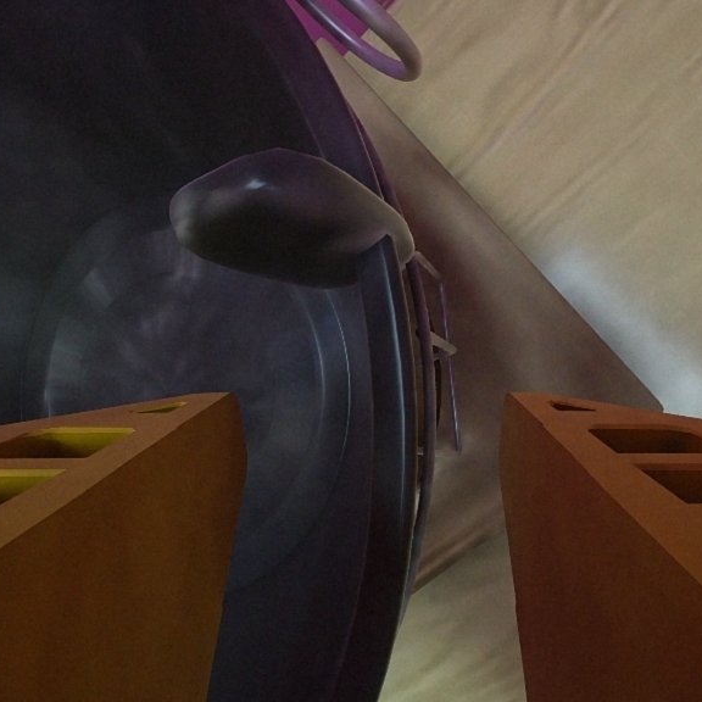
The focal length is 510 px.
(1) Work out how far the gripper fingertips are from the wire stand near [421, 311]. Report lengths in millimetres.
Solution: 24 mm.
(2) Would the hand remain short of the spot at pixel [666, 240] following a 200 mm forward move along its axis?
Solution: No.
(3) Starting from the current fingertip position, how should the arm move in the gripper frame to reach the spot at pixel [489, 23] (millimetres)?
Solution: 44 mm to the right, 63 mm up and 200 mm forward.
